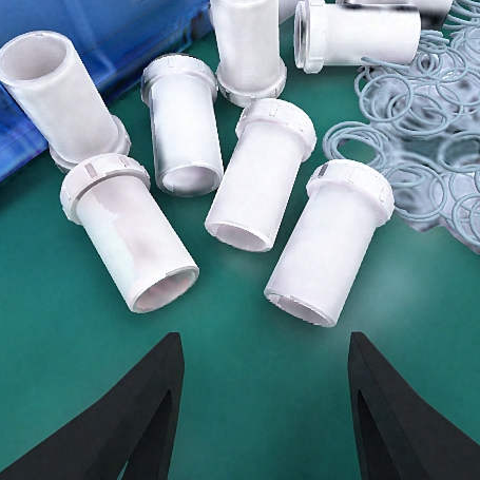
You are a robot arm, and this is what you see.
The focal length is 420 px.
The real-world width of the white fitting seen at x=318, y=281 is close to 2.4 centimeters.
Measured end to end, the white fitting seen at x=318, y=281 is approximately 5.5 centimeters.
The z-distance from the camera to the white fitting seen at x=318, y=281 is 12.4 centimeters.
